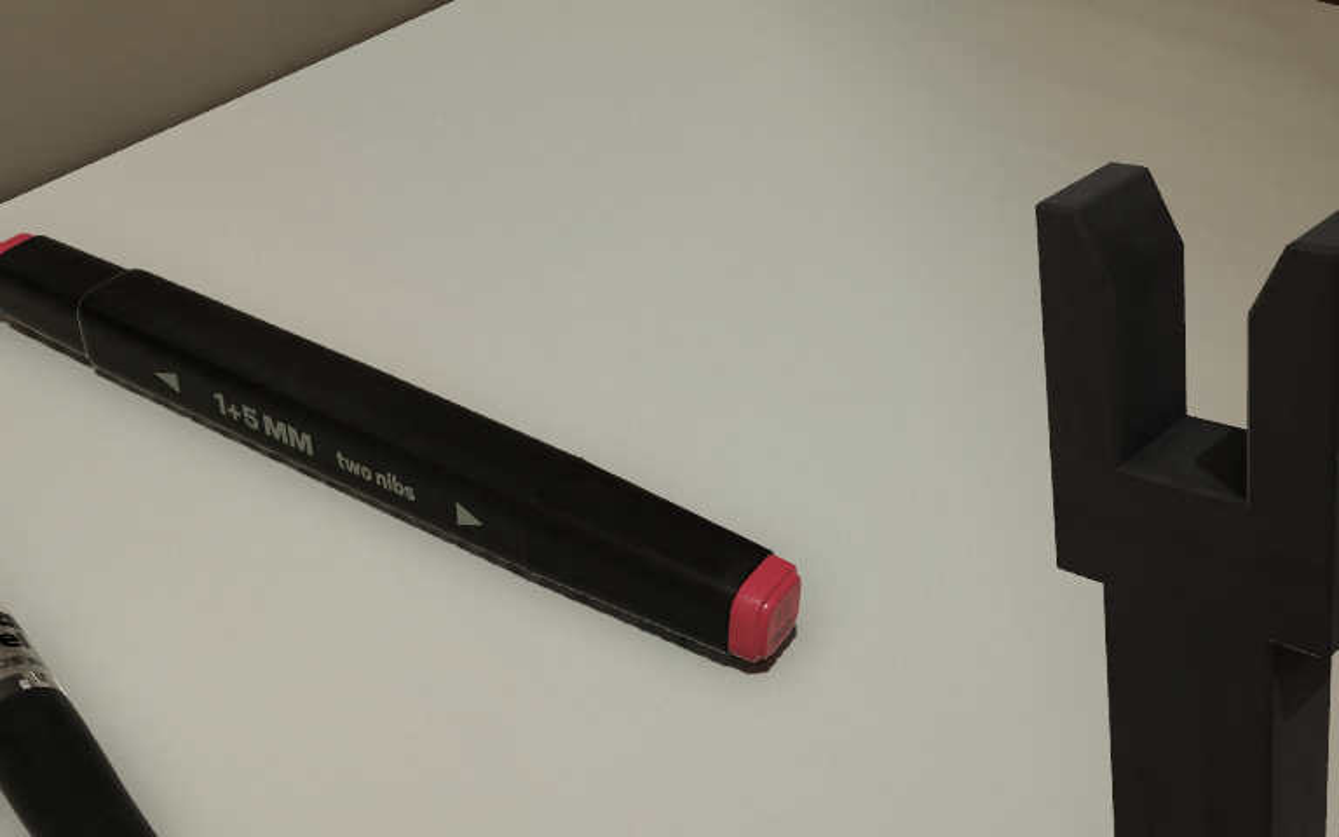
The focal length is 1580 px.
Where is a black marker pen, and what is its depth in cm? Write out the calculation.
Position in the image: (168, 332)
Edges: (292, 461), (340, 354)
Span in the image = sqrt((340 - 292)^2 + (461 - 354)^2) = 117 px
True span: about 1.8 cm
Distance = focal length * true span / span in the image = 1580 * 1.8 / 117 = 24.3 cm
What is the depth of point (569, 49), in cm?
37.3
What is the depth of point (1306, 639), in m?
0.078
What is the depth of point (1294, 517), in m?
0.076
